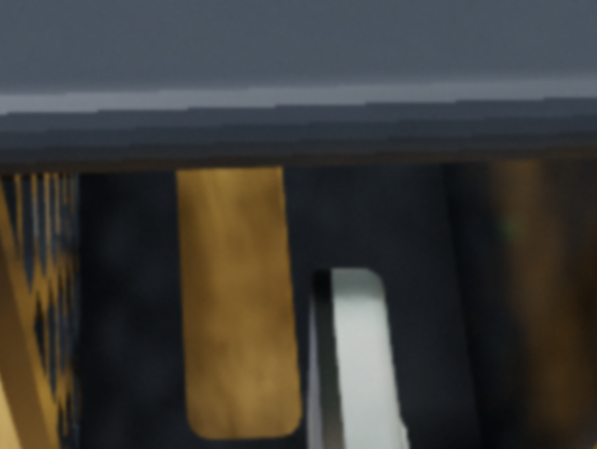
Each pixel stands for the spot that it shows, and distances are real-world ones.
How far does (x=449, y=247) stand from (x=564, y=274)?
0.06 metres

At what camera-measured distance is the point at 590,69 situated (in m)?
0.10

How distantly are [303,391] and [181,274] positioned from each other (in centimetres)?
3.2

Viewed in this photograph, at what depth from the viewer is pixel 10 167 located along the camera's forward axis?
10.0cm

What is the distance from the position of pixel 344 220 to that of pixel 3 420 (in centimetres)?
6.9

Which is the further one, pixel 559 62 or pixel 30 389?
pixel 30 389

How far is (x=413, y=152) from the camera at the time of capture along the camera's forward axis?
103 millimetres

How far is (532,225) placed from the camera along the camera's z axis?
0.630 feet

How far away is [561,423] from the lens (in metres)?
0.18

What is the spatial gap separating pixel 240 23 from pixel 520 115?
0.02 metres

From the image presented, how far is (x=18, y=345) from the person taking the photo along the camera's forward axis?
0.420ft

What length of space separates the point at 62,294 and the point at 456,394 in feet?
0.25

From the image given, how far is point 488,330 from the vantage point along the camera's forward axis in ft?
0.72

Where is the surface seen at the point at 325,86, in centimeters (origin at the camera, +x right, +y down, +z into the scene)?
(0.2, -1.0, 10.0)

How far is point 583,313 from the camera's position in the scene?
17.1 centimetres

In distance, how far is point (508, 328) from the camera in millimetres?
206

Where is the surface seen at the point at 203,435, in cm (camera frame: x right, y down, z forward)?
(-1.6, 3.5, 22.7)

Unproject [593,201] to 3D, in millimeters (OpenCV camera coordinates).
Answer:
(35, -3, 166)
